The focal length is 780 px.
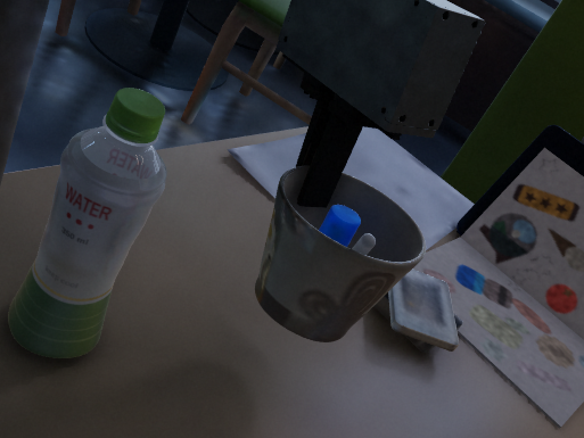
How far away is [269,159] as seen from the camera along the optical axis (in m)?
0.863

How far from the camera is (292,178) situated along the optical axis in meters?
0.566

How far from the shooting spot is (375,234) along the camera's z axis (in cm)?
59.9

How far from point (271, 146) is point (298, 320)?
1.206ft

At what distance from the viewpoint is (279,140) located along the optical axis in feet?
2.975

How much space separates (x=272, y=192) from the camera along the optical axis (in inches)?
32.15

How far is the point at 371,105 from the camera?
50.5 centimetres

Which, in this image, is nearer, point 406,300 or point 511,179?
point 406,300

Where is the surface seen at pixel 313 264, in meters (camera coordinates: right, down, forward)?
(0.014, 0.030, 0.522)

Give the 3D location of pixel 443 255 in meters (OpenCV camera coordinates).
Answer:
(0.168, 0.040, 0.859)

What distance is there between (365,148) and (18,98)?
0.838 metres

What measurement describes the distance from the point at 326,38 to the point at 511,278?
0.445 m

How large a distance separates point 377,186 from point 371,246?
0.439 metres

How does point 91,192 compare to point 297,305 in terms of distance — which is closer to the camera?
point 91,192

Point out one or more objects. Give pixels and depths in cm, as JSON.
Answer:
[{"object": "whitish-grey rounded rectangular slab", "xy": [413, 305], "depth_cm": 71.9}, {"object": "chair", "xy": [262, 1], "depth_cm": 211.8}, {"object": "open booklet", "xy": [565, 238], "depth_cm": 87.7}, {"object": "water bottle", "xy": [71, 299], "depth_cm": 51.2}]

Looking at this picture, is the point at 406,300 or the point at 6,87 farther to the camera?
the point at 406,300

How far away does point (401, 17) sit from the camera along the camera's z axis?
0.485 metres

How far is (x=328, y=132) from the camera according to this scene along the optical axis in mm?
554
